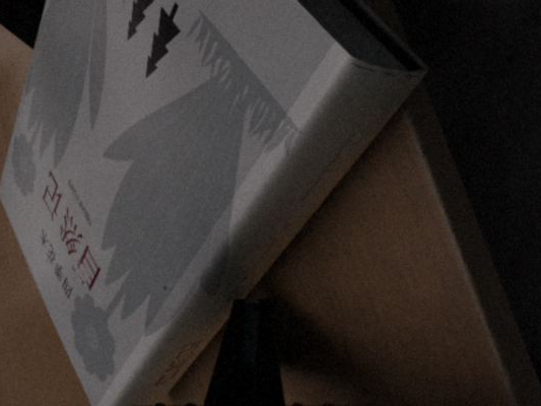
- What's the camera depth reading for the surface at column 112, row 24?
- around 19.1 centimetres
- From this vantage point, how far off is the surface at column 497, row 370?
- around 14.4 centimetres
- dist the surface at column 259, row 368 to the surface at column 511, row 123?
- around 22.3 centimetres
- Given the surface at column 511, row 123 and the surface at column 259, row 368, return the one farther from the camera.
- the surface at column 511, row 123
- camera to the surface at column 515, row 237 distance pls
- around 30.5 centimetres
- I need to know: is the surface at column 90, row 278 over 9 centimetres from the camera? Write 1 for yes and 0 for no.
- 1
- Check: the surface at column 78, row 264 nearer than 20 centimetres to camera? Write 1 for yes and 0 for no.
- 0
